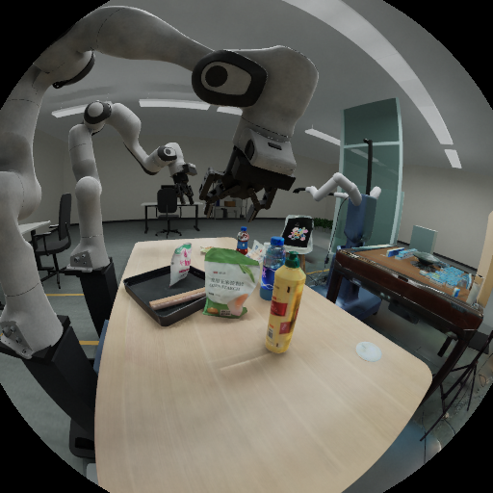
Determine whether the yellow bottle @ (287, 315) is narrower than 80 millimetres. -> Yes.
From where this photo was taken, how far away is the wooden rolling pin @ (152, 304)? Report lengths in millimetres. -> Around 477 millimetres.
